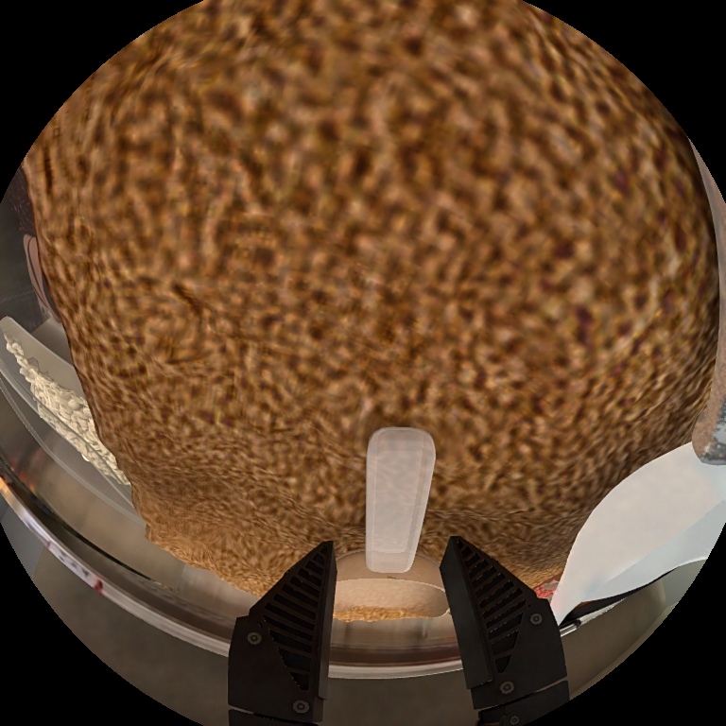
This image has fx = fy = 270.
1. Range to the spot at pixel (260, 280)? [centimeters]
6.8 cm
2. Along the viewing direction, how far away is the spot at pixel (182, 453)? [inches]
4.1 in
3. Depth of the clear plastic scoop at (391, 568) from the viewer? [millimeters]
98 mm
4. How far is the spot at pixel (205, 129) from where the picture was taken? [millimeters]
38 mm
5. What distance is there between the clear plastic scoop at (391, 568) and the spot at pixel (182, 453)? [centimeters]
11.1 cm
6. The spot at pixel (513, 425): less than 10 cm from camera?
yep
